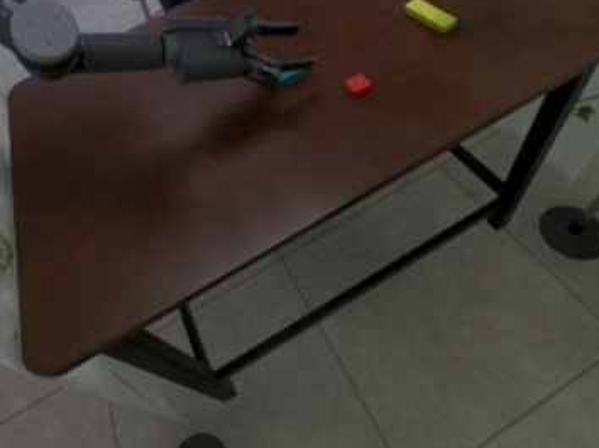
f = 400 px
Point (x=241, y=24) — depth? No need to be exact.

Around 45 cm.

What's the camera depth reading for point (x=176, y=332)? No need to be exact.

Around 126 cm.

Is point (x=503, y=225) more distant from the camera than 84 cm?

Yes.

